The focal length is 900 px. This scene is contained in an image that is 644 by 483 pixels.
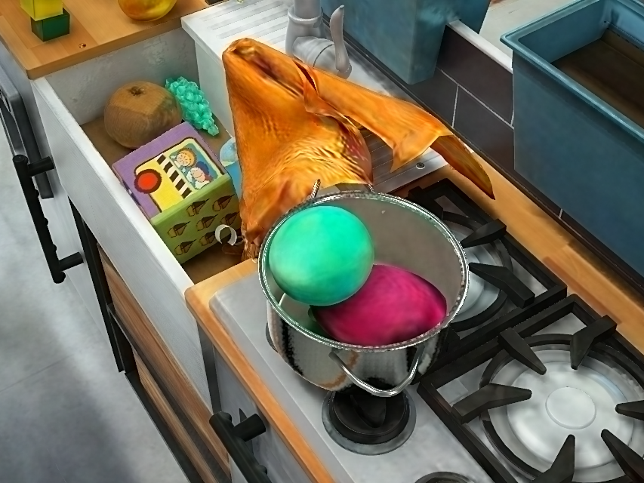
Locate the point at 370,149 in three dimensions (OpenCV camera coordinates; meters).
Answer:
(0.042, -0.080, 0.779)

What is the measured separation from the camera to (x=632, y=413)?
0.558 metres

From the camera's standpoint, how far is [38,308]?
139.6cm

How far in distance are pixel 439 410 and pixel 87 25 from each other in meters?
0.561

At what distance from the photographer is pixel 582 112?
0.576 metres

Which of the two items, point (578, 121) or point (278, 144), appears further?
point (278, 144)

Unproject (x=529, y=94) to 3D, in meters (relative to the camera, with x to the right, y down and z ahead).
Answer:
(0.141, -0.100, 0.617)

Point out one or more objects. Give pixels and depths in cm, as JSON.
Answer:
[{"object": "green ball", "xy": [320, 246], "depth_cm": 53.4}, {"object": "orange towel", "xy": [269, 104], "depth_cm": 65.3}, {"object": "faucet lever", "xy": [331, 55], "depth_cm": 76.7}]

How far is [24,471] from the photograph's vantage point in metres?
1.203

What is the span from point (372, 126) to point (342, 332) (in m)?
0.144

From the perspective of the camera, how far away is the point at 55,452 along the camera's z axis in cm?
122.3

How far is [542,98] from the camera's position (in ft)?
1.988

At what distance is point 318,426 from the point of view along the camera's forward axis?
1.882 ft

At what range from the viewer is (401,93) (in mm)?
829

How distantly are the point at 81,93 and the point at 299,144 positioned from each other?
0.380m

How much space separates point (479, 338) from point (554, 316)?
0.192 feet

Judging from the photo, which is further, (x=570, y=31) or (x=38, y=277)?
(x=38, y=277)

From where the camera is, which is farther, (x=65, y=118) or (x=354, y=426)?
(x=65, y=118)
